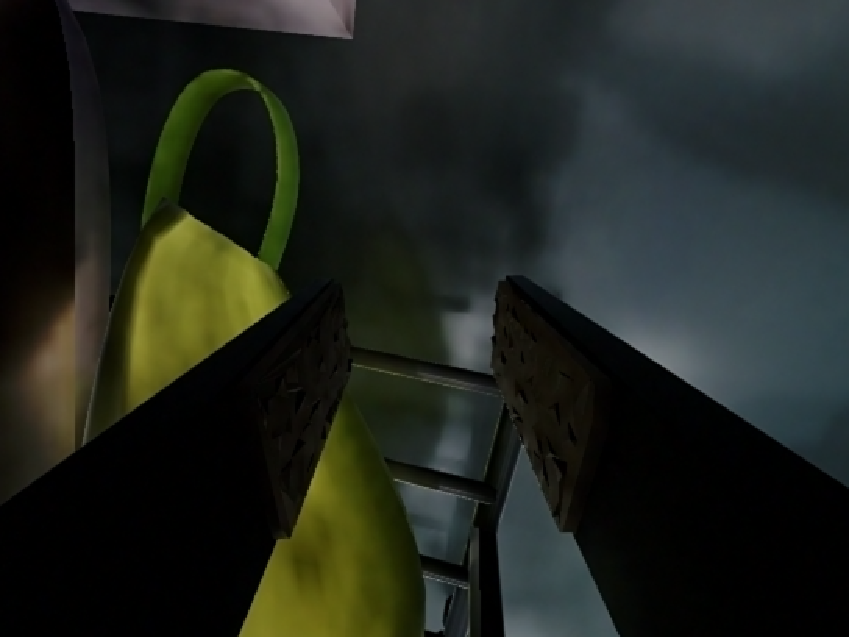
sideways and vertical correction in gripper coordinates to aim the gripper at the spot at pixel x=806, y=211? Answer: Right by 34.3 centimetres and up by 1.6 centimetres
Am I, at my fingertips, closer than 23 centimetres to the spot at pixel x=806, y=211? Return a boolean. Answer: False
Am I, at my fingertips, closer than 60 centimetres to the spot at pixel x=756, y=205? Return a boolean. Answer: True
